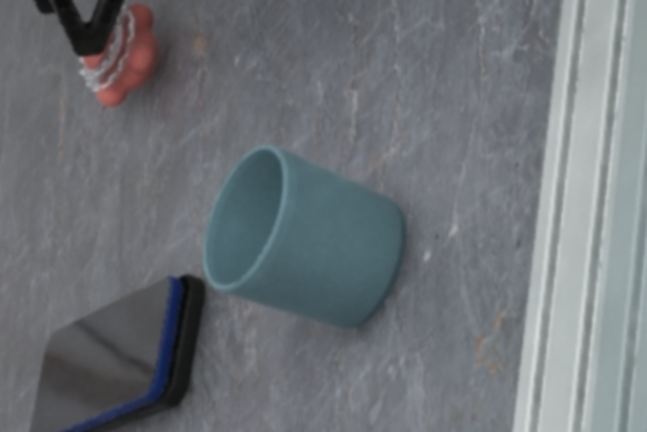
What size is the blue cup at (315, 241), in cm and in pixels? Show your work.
True size: about 9.8 cm
Opposite edges: (213, 207), (399, 269)
Size in the image = sqrt((399 - 213)^2 + (269 - 207)^2) = 196 px
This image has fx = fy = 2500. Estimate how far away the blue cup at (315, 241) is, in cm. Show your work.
Distance = focal length * true size / size in the image = 2500 * 9.8 / 196 = 125.0 cm
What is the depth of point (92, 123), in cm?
156.1
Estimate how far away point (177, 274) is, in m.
1.38
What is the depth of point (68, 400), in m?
1.41
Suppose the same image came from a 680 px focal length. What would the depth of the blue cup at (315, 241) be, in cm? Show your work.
Distance = focal length * true size / size in the image = 680 * 9.8 / 196 = 34.0 cm
